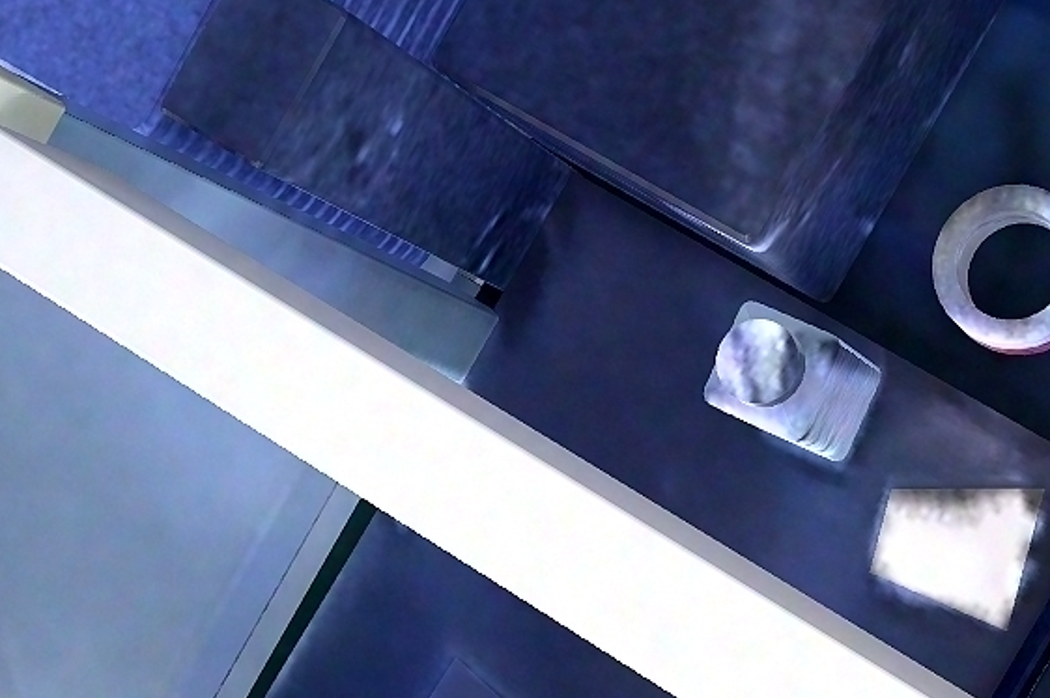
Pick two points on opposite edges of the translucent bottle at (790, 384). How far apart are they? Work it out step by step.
Actual size ≈ 5.5 cm
Opposite edges: (769, 432), (816, 326)
Size in pixels = √((816 − 769)² + (432 − 326)²) = 116 px
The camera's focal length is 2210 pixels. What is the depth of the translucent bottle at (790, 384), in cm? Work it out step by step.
Depth = focal length × actual size / size in pixels = 2210 × 5.5 / 116 = 104.8 cm
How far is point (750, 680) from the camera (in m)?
0.659
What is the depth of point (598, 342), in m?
1.177
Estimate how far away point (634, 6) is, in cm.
104.5
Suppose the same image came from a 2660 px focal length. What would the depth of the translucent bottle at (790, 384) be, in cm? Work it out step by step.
Depth = focal length × actual size / size in pixels = 2660 × 5.5 / 116 = 126.1 cm
